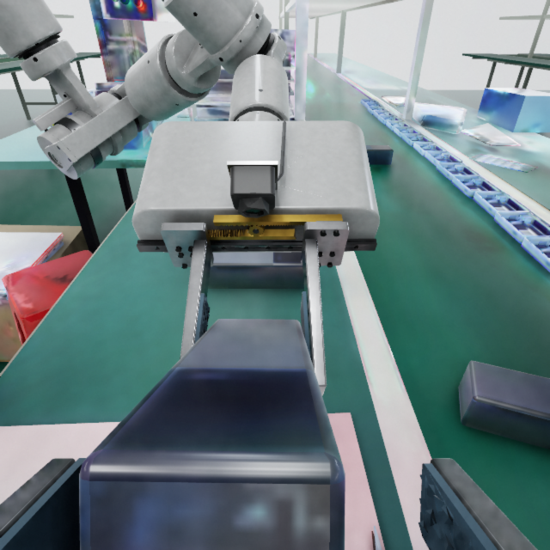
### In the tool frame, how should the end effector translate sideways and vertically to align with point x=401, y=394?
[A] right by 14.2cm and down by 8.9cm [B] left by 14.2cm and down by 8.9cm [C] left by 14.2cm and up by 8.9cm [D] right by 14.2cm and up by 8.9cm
A

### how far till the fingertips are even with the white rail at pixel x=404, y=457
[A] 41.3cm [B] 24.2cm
B

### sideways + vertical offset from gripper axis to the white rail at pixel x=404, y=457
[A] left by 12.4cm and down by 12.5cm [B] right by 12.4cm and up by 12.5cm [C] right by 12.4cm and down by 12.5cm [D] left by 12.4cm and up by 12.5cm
C

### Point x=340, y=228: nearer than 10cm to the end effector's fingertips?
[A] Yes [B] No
B

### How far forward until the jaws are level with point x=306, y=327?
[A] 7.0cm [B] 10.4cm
B

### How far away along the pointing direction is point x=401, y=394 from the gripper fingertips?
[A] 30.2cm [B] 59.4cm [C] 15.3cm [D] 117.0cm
A

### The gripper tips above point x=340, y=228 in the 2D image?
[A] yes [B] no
B

